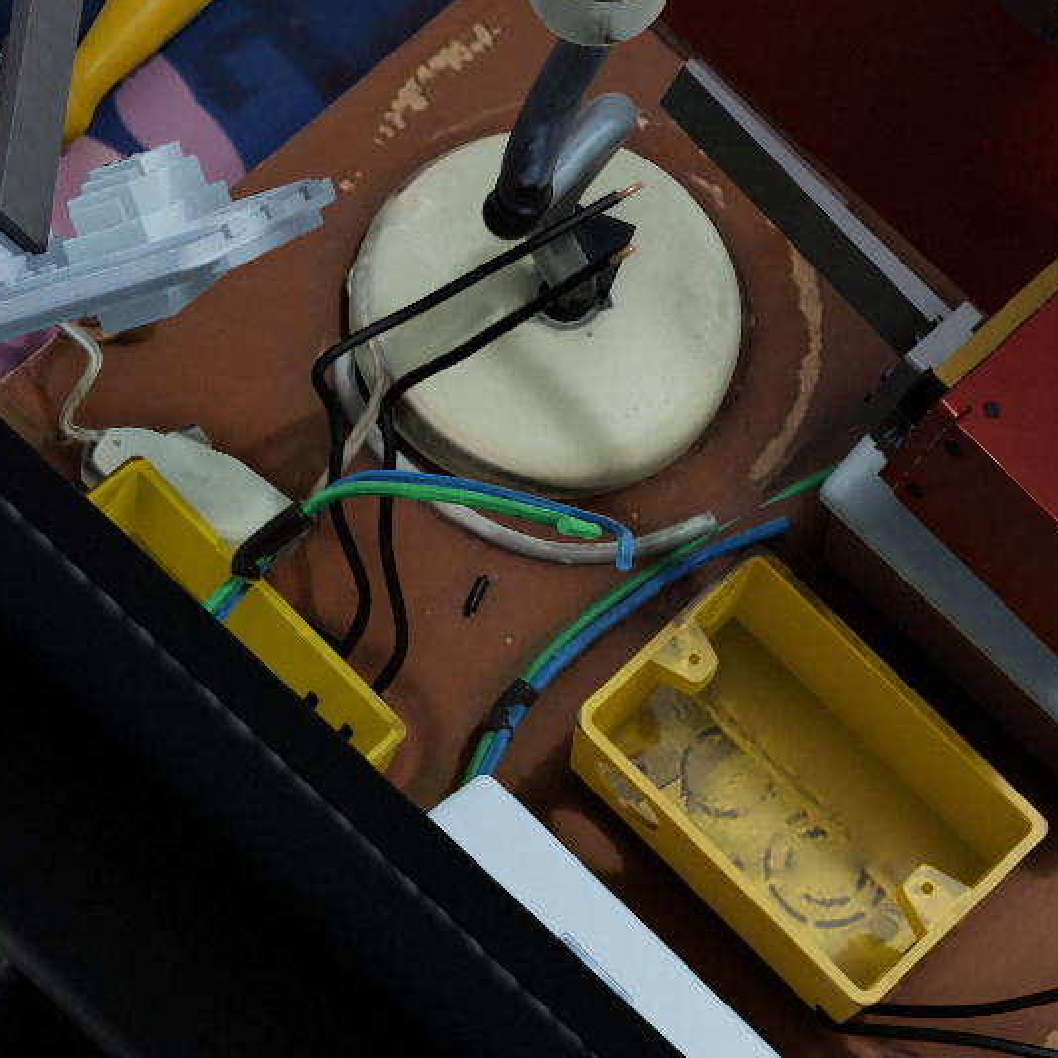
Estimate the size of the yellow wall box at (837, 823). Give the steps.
Actual size ≈ 10.9 cm
Edge pixels: (653, 638), (946, 932)
Apparent size = √((946 - 653)² + (932 - 638)²) = 415 px
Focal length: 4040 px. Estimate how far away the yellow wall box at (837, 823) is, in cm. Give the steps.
Depth = focal length × actual size / apparent size = 4040 × 10.9 / 415 = 106.1 cm
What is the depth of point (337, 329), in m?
1.167
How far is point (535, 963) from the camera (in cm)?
53.8
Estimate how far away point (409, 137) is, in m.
1.192
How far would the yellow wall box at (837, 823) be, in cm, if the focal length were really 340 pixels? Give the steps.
Depth = focal length × actual size / apparent size = 340 × 10.9 / 415 = 8.9 cm
